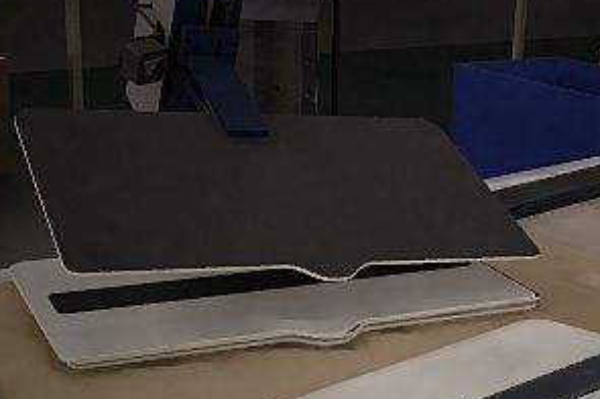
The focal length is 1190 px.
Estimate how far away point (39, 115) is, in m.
0.692
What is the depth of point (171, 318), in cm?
65.1
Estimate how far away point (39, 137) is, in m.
0.673
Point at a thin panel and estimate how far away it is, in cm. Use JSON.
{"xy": [129, 204], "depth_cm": 64.2}
